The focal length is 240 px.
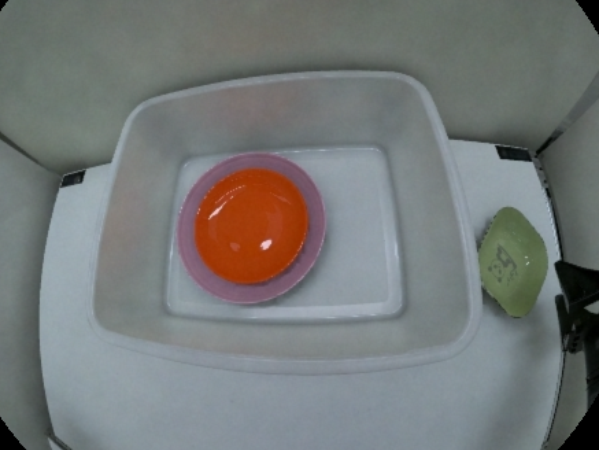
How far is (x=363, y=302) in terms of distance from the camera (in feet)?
0.956

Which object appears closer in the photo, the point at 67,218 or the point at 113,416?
the point at 113,416

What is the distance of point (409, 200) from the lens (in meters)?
0.280

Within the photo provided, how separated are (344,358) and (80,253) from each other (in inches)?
19.72

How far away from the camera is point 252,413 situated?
25.9cm

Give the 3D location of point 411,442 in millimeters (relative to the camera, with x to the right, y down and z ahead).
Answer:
(162, 311, 226)

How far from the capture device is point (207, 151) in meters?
0.357

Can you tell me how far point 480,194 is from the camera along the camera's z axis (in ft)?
1.056

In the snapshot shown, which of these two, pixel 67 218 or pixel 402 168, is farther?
pixel 67 218

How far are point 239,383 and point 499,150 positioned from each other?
1.908 ft

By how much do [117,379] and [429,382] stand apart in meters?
0.484

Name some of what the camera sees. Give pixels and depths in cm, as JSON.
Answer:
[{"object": "orange round plate", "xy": [266, 210], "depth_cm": 31.8}, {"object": "green square dish", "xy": [514, 246], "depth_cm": 28.8}]

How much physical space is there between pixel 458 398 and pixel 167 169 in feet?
1.821

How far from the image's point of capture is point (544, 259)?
0.812ft

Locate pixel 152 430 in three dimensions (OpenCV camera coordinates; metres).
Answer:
(-0.232, 0.338, 0.247)

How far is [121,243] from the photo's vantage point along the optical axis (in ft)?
0.777

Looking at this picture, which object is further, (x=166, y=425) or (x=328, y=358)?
(x=166, y=425)

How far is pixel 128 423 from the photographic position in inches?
9.78
